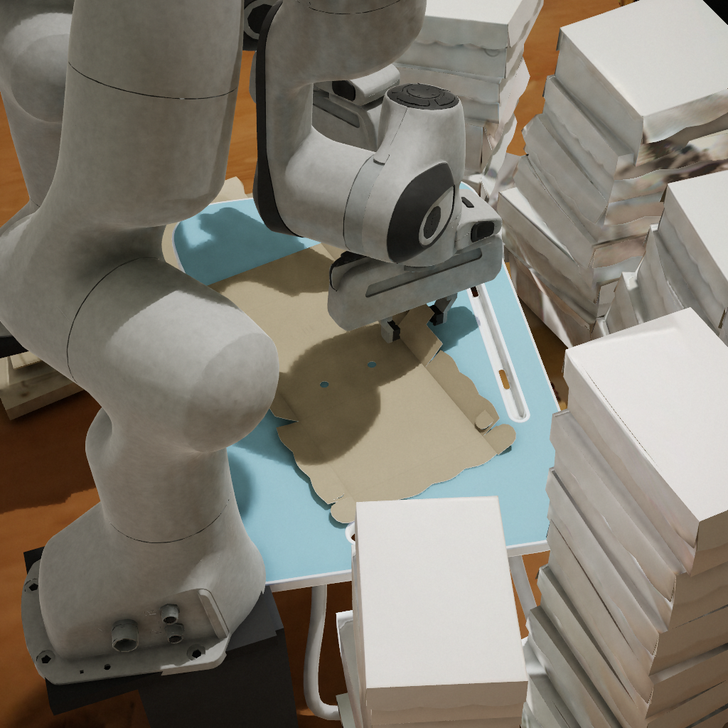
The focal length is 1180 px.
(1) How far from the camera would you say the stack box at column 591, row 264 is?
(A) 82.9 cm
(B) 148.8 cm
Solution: (B) 148.8 cm
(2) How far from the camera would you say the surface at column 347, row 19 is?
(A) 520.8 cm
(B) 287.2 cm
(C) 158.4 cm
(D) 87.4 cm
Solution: (D) 87.4 cm
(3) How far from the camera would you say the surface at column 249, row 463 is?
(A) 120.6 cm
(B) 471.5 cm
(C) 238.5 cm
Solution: (A) 120.6 cm
